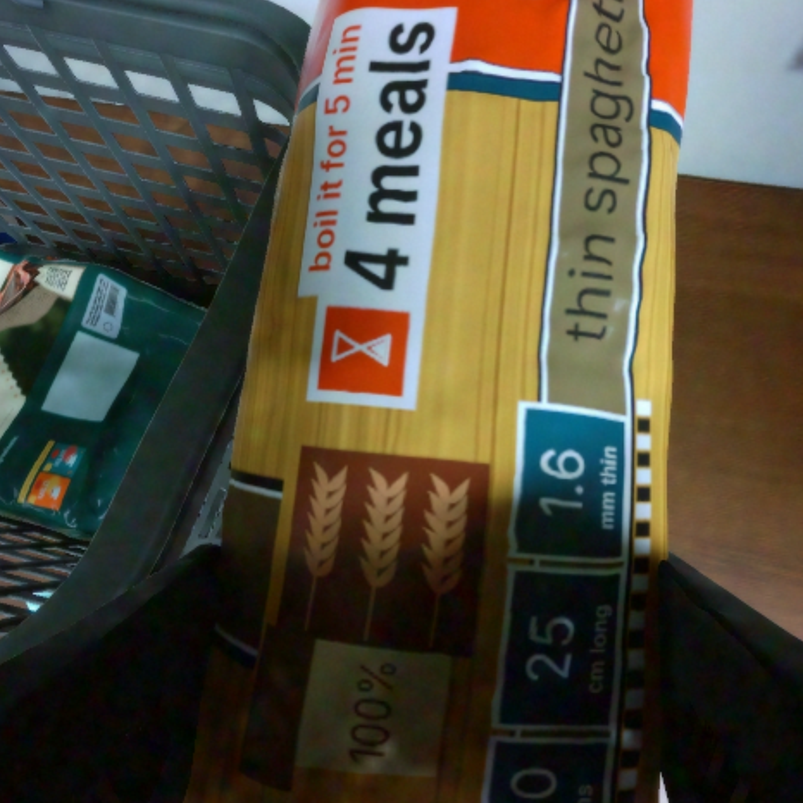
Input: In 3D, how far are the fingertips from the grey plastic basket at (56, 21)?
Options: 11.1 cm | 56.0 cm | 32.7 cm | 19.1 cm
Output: 32.7 cm
